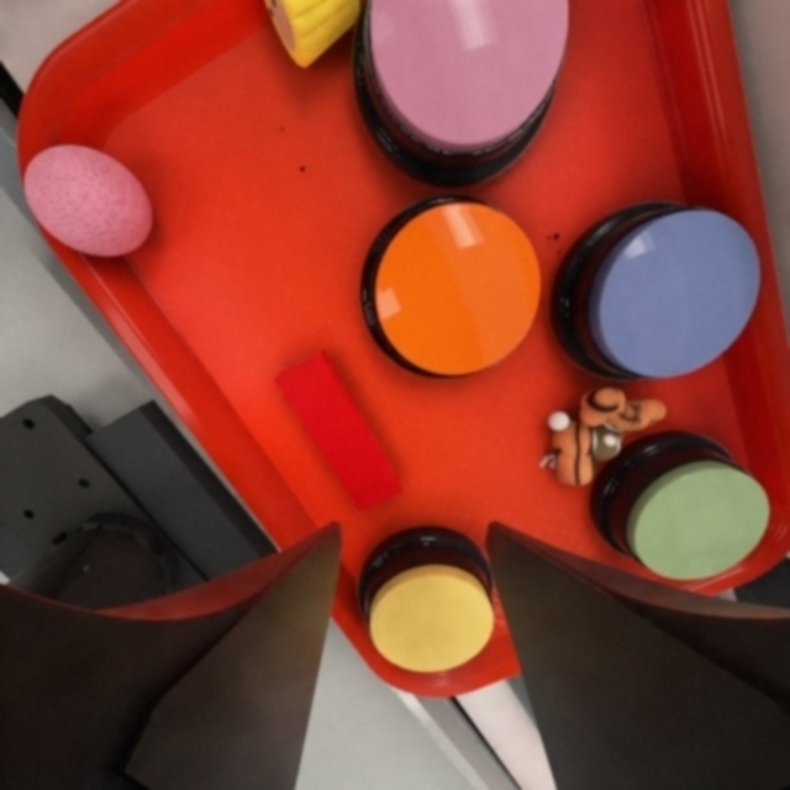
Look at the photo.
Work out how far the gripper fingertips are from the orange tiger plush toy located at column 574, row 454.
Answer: The orange tiger plush toy located at column 574, row 454 is located 11.5cm from the end effector's fingertips.
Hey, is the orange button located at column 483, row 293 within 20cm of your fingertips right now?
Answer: yes
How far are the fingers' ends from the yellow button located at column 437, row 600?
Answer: The gap between the jaw tips and the yellow button located at column 437, row 600 is about 9.9cm.
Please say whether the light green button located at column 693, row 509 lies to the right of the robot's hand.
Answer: yes
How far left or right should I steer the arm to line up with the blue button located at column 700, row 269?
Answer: The left-right offset of the blue button located at column 700, row 269 with respect to the end effector is 12.0cm right.
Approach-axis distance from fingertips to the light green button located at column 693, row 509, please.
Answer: Measured along the approach axis, the fingertips are short of the light green button located at column 693, row 509 by 4.6cm.
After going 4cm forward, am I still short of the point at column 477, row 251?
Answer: yes
